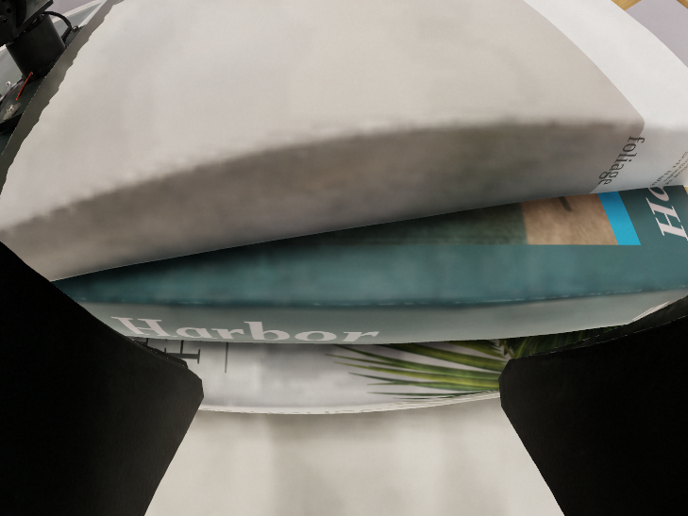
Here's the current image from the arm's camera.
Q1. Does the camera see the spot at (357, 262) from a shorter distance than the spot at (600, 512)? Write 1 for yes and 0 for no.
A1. 0

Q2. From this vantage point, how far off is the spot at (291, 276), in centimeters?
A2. 8.5

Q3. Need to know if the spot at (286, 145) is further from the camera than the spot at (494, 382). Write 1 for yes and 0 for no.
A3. 0

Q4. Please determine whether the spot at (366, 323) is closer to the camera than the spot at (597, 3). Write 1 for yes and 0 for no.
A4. 1

